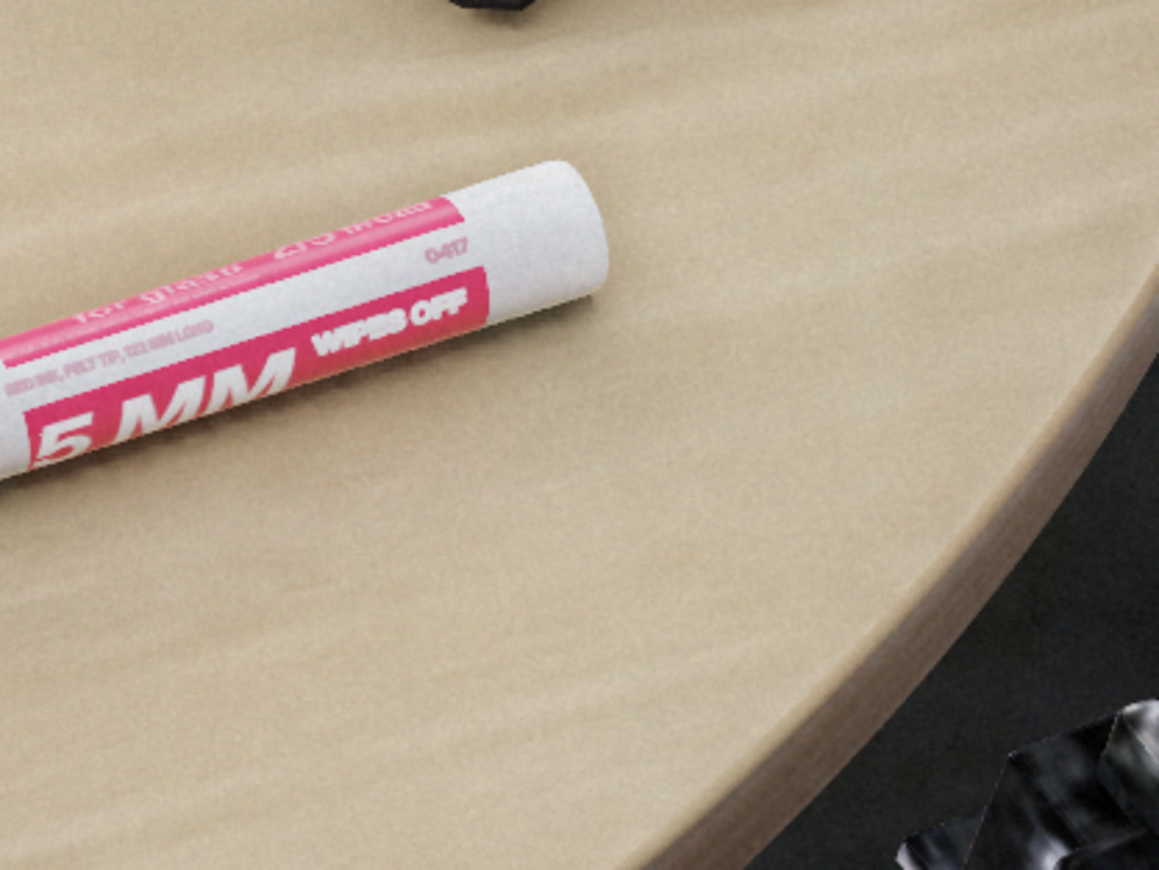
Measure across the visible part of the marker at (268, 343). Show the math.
Actual size ~ 1.7 cm
Edge pixels: (242, 261), (283, 388)
Size in pixels = sqrt((283 - 242)**2 + (388 - 261)**2) = 133 px
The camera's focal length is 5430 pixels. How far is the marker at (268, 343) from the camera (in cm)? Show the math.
Depth = focal length * actual size / size in pixels = 5430 * 1.7 / 133 = 69.4 cm
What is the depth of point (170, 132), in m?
0.730
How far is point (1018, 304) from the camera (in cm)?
72.0
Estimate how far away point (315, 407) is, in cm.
70.1
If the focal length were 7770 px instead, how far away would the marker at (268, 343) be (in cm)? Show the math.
Depth = focal length * actual size / size in pixels = 7770 * 1.7 / 133 = 99.3 cm
